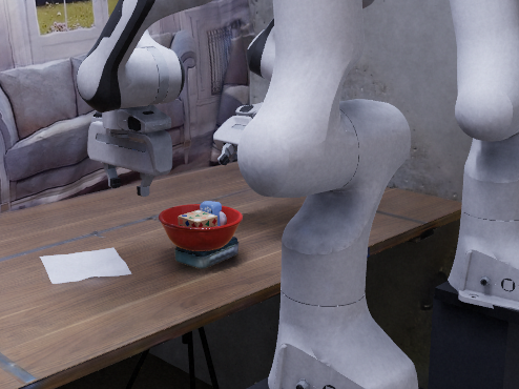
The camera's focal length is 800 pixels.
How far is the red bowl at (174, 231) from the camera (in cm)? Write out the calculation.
Physical size: about 14.1 cm
Edge pixels: (164, 227), (237, 227)
Size in pixels = 237 - 164 = 73 px
Distance from the camera = focal length * physical size / size in pixels = 800 * 14.1 / 73 = 154.5 cm
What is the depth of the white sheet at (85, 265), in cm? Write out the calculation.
Physical size: about 15.0 cm
Edge pixels: (46, 270), (123, 261)
Size in pixels = sqrt((123 - 46)^2 + (270 - 261)^2) = 78 px
Distance from the camera = focal length * physical size / size in pixels = 800 * 15.0 / 78 = 153.8 cm
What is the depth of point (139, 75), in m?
1.270
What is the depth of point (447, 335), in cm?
142.6
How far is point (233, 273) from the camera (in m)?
1.525
